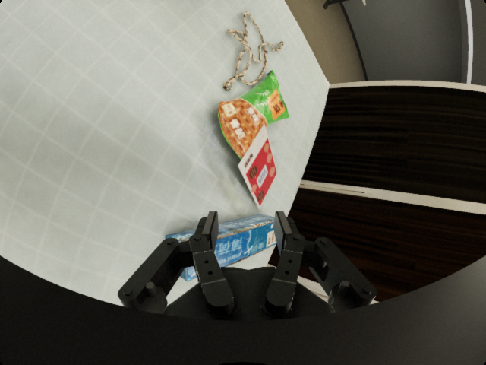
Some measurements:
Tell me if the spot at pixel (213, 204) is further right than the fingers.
No
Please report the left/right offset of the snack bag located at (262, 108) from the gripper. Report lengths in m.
Right 0.029 meters
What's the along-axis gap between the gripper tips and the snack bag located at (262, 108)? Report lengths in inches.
7.5 inches
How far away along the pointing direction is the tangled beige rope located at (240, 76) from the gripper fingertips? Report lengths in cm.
21.1 centimeters
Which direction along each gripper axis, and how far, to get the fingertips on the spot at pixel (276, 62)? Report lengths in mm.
Right 73 millimeters; up 201 millimeters; forward 323 millimeters
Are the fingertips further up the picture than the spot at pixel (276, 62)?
No
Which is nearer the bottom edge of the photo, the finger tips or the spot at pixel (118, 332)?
The spot at pixel (118, 332)
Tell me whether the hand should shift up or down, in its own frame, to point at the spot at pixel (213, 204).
Down
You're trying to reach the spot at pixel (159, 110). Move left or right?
Left
